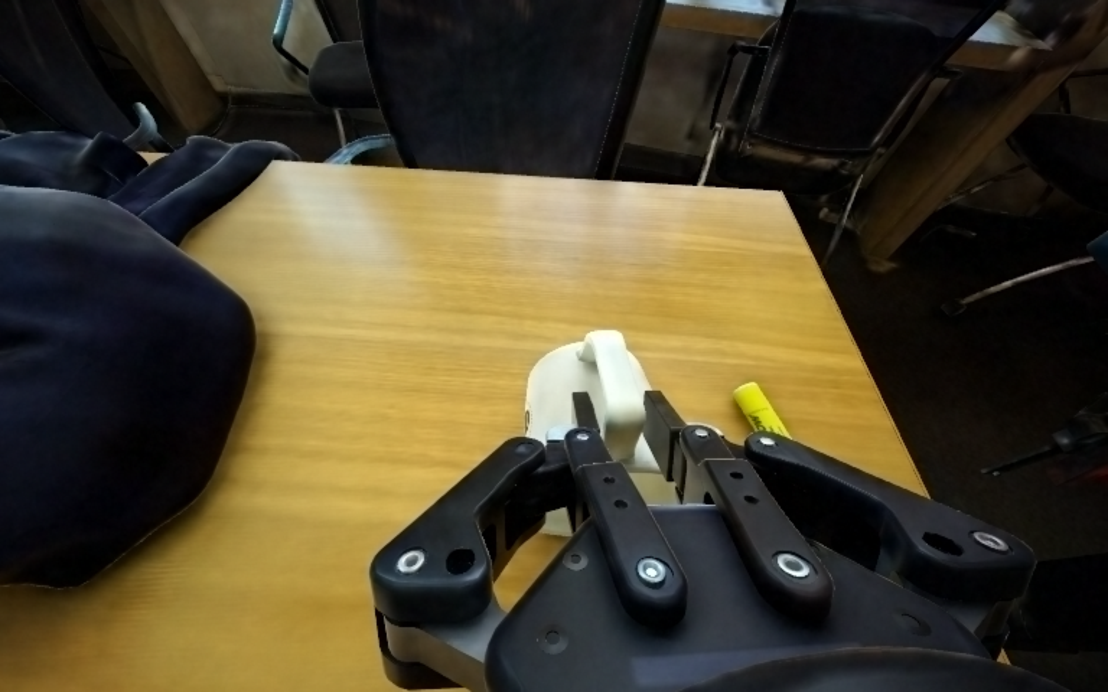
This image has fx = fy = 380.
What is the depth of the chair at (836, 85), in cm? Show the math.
Physical span ≈ 48.2 cm
Endpoints: (763, 36), (903, 130)
Span in the image = √((903 - 763)² + (130 - 36)²) = 169 px
Distance = focal length × physical span / span in the image = 380 × 48.2 / 169 = 108.4 cm
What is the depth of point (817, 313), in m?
0.346
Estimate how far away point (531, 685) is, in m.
0.056
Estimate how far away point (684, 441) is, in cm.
12.2
